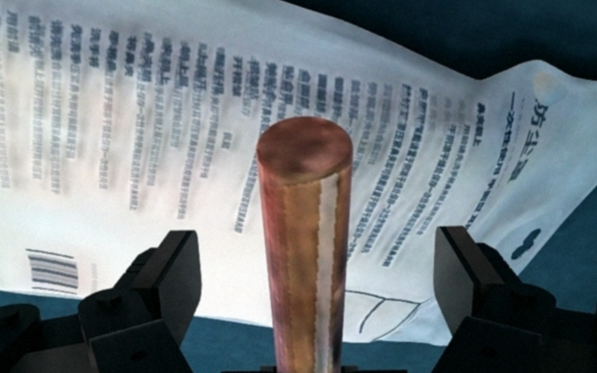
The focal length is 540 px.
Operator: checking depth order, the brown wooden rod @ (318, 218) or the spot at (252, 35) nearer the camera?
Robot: The brown wooden rod @ (318, 218) is closer to the camera.
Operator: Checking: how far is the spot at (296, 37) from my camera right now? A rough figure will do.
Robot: Around 9in.
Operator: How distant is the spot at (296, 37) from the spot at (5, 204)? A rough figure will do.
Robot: Looks like 6in.
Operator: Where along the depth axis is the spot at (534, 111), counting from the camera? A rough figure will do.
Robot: Around 10in.
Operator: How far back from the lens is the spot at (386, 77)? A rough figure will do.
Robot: I'd say 9in.
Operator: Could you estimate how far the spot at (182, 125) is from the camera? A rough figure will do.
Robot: 9in.
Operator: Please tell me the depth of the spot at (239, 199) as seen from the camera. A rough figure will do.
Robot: It's 10in away.
